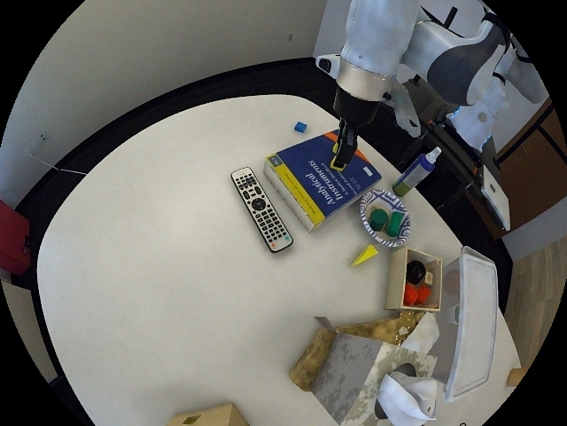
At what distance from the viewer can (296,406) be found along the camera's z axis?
0.25 metres

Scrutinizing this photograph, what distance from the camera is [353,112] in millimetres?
275

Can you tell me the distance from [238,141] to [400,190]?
1.518ft

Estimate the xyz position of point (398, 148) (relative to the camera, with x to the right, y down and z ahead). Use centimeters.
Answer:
(123.3, -69.0, 183.5)

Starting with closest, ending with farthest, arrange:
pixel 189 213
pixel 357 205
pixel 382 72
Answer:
pixel 382 72 < pixel 189 213 < pixel 357 205

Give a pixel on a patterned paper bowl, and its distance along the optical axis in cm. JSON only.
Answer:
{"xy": [392, 203], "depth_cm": 46.5}

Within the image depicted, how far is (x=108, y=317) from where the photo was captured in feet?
0.87

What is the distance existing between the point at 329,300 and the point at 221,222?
269 millimetres

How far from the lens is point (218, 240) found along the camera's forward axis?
38.4 centimetres

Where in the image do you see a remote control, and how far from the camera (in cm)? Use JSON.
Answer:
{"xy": [263, 213], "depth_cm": 40.0}

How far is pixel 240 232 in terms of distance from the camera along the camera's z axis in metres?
0.40

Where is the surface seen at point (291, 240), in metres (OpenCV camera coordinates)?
(0.016, 0.054, 0.385)

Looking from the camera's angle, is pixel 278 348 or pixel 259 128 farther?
pixel 259 128

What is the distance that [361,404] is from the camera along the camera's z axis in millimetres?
135

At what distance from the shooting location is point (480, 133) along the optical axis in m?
0.38

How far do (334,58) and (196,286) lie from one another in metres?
0.46

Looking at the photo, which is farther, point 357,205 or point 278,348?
point 357,205

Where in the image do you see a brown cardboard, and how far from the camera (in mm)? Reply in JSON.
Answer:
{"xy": [399, 332], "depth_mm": 293}

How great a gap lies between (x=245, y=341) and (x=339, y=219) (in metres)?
0.32

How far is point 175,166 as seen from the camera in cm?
44.6

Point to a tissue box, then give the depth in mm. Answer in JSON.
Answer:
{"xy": [396, 395], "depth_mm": 118}
